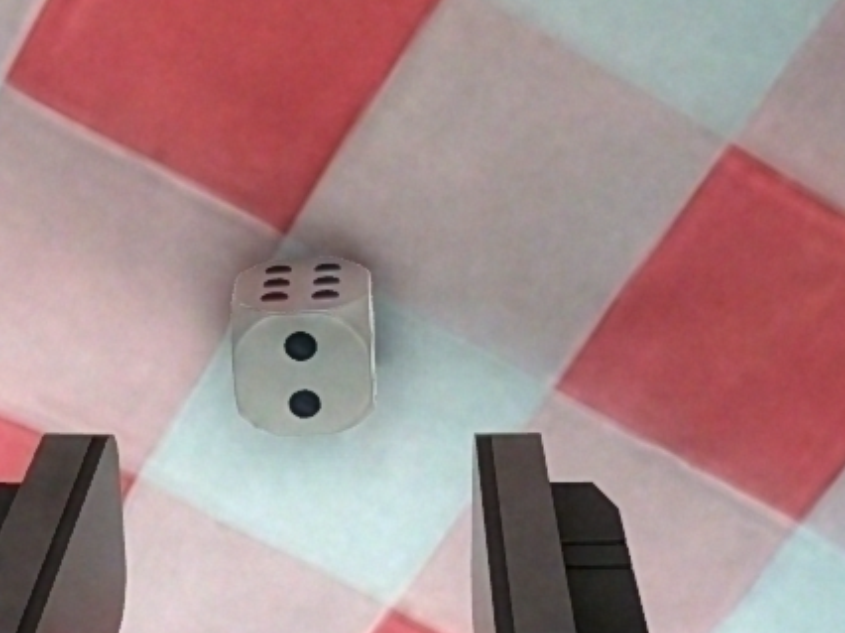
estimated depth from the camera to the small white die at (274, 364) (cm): 21
